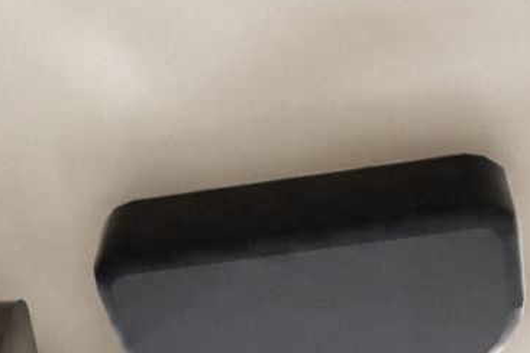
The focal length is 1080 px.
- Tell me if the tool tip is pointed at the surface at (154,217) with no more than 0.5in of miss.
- Nope.
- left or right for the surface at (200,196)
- Pretty sure it's left.
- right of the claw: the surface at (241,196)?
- Nope.
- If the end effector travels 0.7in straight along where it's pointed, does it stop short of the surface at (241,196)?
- Nope.
